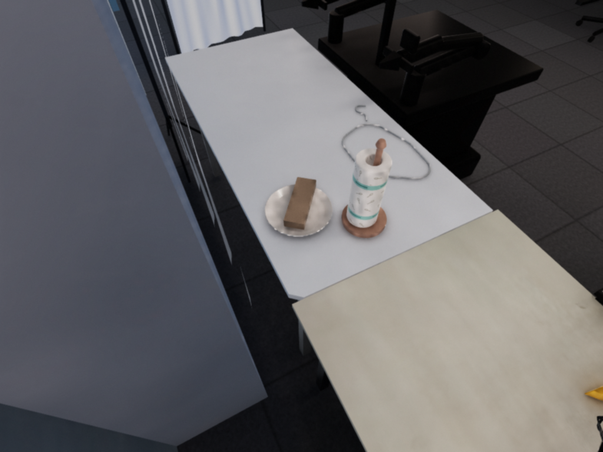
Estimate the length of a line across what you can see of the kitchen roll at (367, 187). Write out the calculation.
Actual size ≈ 8.5 cm
Edge pixels: (351, 183), (383, 192)
Size in pixels = √((383 - 351)² + (192 - 183)²) = 33 px
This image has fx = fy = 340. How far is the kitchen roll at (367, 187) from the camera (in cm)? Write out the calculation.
Distance = focal length · actual size / size in pixels = 340 · 8.5 / 33 = 87.6 cm
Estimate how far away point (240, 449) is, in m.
1.29
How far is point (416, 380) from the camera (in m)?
0.74
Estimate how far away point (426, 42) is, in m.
1.18
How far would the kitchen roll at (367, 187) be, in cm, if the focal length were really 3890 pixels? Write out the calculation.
Distance = focal length · actual size / size in pixels = 3890 · 8.5 / 33 = 1002.0 cm
